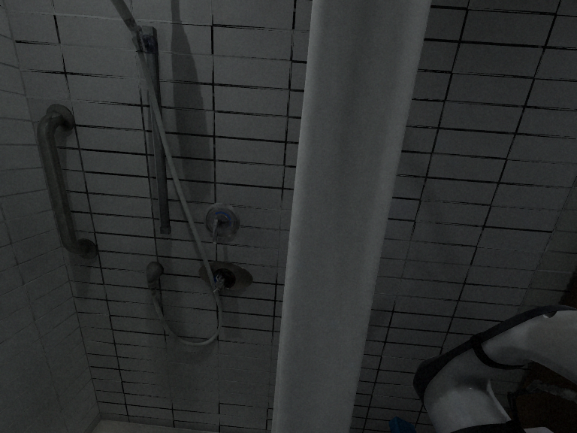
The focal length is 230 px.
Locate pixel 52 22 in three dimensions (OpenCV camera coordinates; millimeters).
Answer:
(-681, -557, 659)

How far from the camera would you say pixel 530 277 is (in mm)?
818

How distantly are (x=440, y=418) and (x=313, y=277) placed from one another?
0.881ft

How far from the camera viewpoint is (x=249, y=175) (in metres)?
0.760

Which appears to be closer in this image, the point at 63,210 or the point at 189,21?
the point at 189,21

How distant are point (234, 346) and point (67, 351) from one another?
672 mm

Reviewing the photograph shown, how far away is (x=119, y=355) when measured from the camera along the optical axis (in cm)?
101.5

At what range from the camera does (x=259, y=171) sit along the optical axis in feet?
2.473

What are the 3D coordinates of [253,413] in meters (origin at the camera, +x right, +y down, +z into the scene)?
(-0.165, 0.927, 1.079)

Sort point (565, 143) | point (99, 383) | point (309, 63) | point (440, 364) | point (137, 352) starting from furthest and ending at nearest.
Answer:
point (99, 383), point (137, 352), point (565, 143), point (440, 364), point (309, 63)

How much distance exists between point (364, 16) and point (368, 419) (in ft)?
4.724

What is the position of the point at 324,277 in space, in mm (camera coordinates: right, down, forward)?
(46, 79, 298)

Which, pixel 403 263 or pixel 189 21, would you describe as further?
pixel 403 263

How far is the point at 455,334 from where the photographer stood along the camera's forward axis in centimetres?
90.2

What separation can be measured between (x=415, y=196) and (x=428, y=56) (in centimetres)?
40.1

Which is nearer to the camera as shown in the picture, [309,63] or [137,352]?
[309,63]

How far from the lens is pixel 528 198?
29.13 inches

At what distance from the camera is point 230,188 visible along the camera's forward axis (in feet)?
2.542

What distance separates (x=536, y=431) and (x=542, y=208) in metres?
0.721

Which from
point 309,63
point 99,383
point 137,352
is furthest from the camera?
point 99,383

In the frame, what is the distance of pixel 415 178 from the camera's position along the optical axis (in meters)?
0.738

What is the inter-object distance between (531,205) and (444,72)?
0.518 m

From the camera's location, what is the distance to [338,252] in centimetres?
28.8
